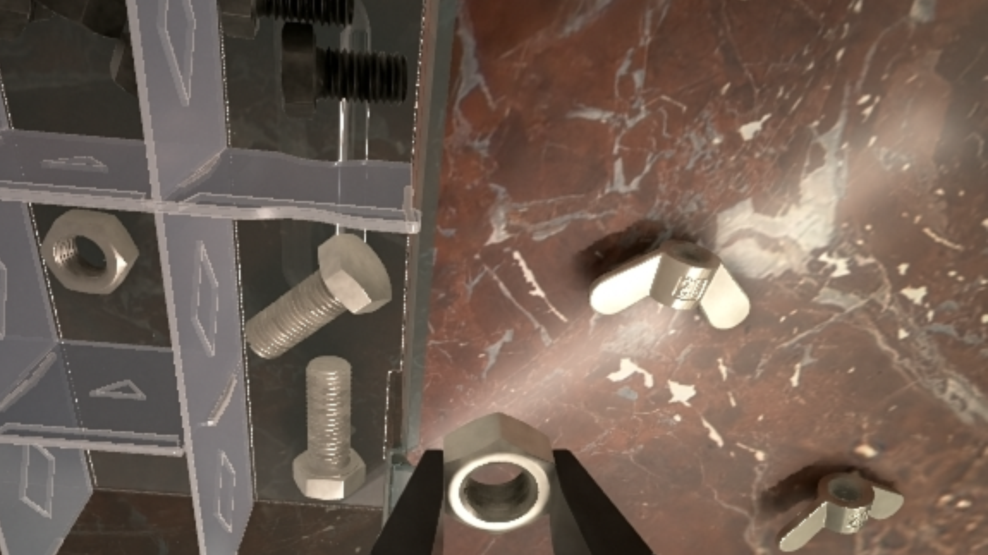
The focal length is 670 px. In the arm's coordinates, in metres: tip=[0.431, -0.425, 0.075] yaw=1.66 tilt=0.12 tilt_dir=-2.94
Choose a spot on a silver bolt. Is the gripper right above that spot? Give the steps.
Silver bolt: at (351, 286)
Spot straight below the gripper: (473, 291)
Error right in the image ≈ -0.037 m
Error up in the image ≈ 0.013 m
Image right, in the arm's axes = (cos(yaw), sin(yaw)) = (cos(1.66), sin(1.66)) = (-0.089, 0.996)
Image up, in the arm's axes = (-sin(yaw), cos(yaw)) = (-0.996, -0.089)
Move = error right × image right + error up × image up = -0.037 × (-0.089, 0.996) + 0.013 × (-0.996, -0.089) = (-0.010, -0.038) m
Goal = tip + move = (0.431, -0.425) + (-0.010, -0.038) = (0.421, -0.463) m
Length of the move = √((-0.010)² + (-0.038)²) = 0.039 m
Lined up (within 0.02 m)? 0.039 ≥ 0.02, so no
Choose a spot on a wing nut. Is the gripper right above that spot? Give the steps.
Wing nut: at (664, 270)
Spot straight below the gripper: (473, 291)
Error right in the image ≈ 0.058 m
Error up in the image ≈ 0.014 m
Image right, in the arm's axes = (cos(yaw), sin(yaw)) = (cos(1.66), sin(1.66)) = (-0.089, 0.996)
Image up, in the arm's axes = (-sin(yaw), cos(yaw)) = (-0.996, -0.089)
Move = error right × image right + error up × image up = 0.058 × (-0.089, 0.996) + 0.014 × (-0.996, -0.089) = (-0.019, 0.057) m
Goal = tip + move = (0.431, -0.425) + (-0.019, 0.057) = (0.412, -0.368) m
Length of the move = √((-0.019)² + 0.057²) = 0.060 m
Lined up (within 0.02 m)? 0.060 ≥ 0.02, so no
